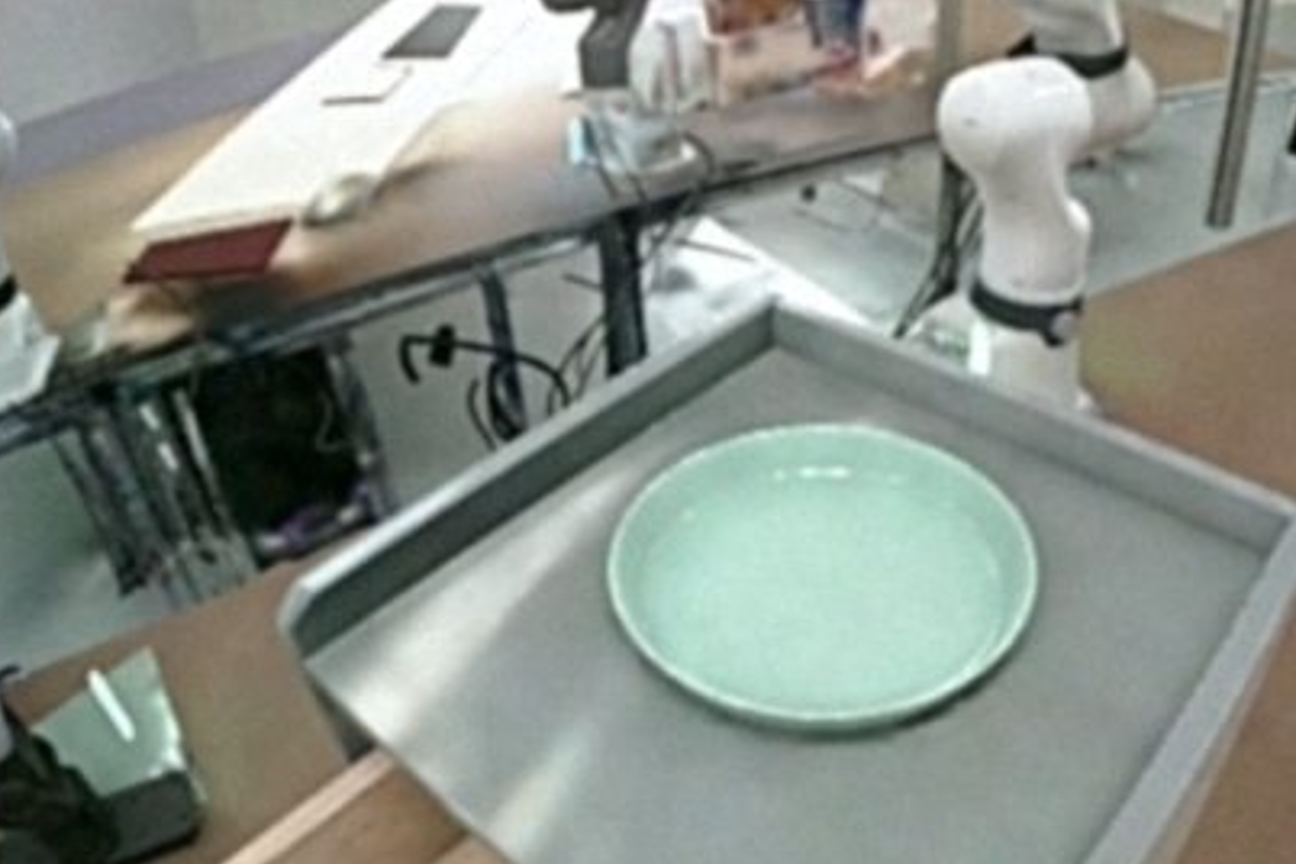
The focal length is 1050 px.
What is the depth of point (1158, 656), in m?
0.43
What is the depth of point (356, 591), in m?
0.44
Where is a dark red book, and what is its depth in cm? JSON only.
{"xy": [175, 262], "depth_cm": 152.6}
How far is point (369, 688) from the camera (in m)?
0.42
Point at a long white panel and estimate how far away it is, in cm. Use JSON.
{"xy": [365, 140], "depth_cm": 192.3}
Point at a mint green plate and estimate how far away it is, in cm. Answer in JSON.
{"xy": [791, 565], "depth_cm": 47.5}
